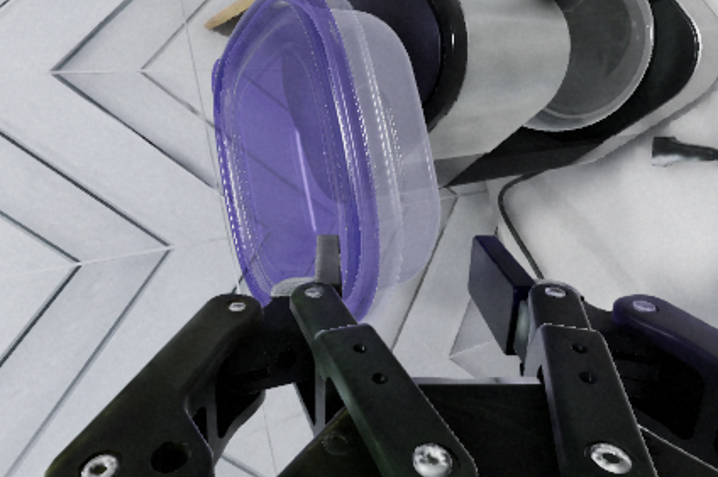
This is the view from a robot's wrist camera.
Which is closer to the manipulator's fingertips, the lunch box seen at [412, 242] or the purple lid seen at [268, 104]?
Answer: the lunch box
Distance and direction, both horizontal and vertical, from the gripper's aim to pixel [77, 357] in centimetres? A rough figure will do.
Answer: left: 20 centimeters, down: 14 centimeters
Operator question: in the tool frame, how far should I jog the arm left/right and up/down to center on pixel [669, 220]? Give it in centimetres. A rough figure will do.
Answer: right: 24 centimeters, down: 7 centimeters
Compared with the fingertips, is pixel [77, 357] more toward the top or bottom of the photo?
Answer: bottom
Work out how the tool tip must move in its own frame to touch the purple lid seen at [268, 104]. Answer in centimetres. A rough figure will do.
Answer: left: 6 centimeters, up: 4 centimeters, forward: 12 centimeters
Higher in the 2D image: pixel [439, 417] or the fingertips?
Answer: the fingertips
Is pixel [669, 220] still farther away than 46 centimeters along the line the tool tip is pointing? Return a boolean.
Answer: false
